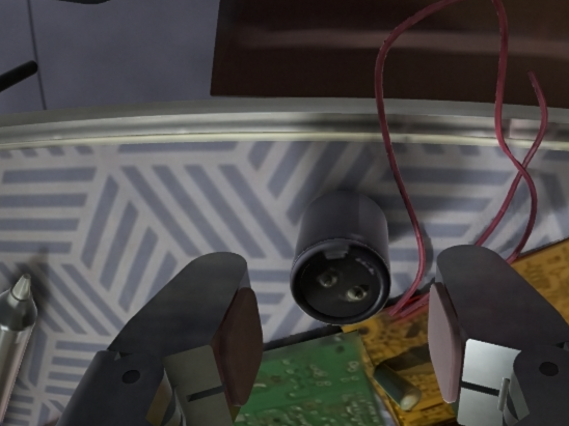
1. The point at [211, 366] vs the large black capacitor located at [345, 270]: is the first one farther from the camera?
nope
2. The point at [548, 372] vs the point at [282, 161]: is the first one farther from the camera?
nope
3. The point at [322, 328] vs the point at [51, 384]: is the first one farther from the camera?
nope
4. The point at [400, 74] vs the point at [161, 151]: is the first one farther from the camera?
yep
5. I'd like to know the distance between the large black capacitor located at [345, 270] and the point at [211, 366]. Report lengths in metres.
0.057 m
